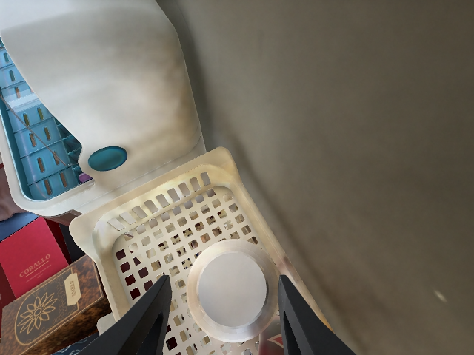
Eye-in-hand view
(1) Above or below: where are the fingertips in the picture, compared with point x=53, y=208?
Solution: below
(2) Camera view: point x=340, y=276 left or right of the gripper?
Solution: right
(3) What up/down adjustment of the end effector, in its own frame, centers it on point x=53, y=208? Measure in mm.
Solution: 70 millimeters down
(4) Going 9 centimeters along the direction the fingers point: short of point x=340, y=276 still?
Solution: no
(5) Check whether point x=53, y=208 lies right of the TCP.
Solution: no
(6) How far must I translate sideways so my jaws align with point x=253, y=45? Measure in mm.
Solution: 15 millimeters right
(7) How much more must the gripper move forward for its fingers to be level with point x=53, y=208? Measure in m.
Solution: ~0.170 meters
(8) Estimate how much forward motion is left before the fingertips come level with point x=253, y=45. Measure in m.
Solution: ~0.078 meters
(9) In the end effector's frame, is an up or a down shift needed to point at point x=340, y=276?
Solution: down
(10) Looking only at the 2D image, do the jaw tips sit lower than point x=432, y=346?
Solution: no
